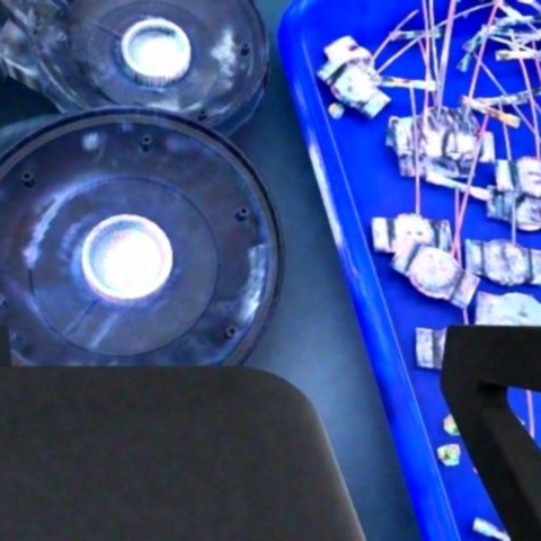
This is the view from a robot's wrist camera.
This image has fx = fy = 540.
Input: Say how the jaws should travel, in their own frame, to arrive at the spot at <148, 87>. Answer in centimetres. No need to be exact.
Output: 3 to the left, 6 up, 17 forward
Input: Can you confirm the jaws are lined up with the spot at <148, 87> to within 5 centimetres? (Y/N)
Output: N
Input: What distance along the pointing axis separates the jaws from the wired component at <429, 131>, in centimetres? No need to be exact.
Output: 19
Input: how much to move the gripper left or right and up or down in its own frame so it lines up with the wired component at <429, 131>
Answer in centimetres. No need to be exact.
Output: 11 to the right, 4 up
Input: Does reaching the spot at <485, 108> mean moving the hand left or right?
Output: right
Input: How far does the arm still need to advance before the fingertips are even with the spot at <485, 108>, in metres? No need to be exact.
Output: 0.19
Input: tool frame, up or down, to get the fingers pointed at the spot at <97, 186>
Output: up
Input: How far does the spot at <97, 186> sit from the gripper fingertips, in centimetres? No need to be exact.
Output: 13
